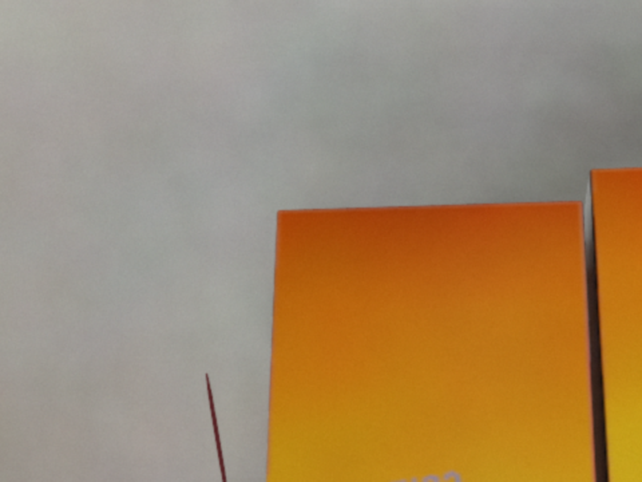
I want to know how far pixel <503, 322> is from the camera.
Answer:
208 mm or so.
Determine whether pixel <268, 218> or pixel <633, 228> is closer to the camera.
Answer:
That's pixel <633, 228>.
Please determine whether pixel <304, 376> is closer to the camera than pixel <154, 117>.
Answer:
Yes.
